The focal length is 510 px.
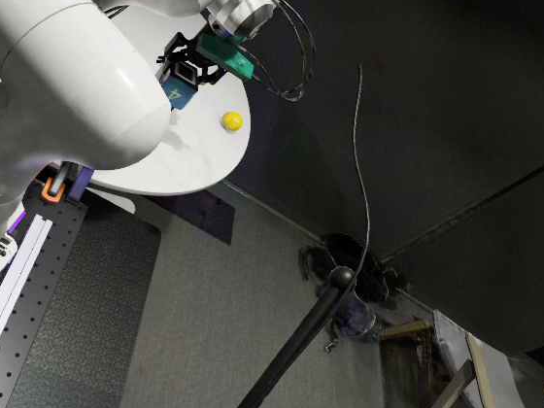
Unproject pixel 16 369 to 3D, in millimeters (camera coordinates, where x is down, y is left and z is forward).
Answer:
(207, 320, 642)

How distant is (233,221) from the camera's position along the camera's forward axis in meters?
2.483

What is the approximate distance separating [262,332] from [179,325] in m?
0.435

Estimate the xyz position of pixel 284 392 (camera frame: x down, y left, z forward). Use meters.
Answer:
(0.781, -0.049, 2.156)

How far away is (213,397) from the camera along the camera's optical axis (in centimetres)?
190.4

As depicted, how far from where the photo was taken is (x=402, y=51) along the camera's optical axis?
6.574 feet

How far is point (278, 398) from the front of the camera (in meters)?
2.119

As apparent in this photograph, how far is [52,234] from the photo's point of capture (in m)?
0.770

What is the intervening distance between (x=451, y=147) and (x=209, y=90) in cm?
131.3

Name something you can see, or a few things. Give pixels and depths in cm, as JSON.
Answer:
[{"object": "armchair", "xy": [485, 396], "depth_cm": 212.3}, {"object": "backpack", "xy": [352, 310], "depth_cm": 260.7}]

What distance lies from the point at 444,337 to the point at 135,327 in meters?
2.039

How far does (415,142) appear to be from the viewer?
234.6cm

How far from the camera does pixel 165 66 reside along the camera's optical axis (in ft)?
3.766

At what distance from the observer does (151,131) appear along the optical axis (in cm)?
43.7

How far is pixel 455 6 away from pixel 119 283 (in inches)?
64.32

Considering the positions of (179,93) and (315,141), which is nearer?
(179,93)

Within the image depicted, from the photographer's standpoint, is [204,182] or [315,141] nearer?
[204,182]

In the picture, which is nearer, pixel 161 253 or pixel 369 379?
pixel 161 253
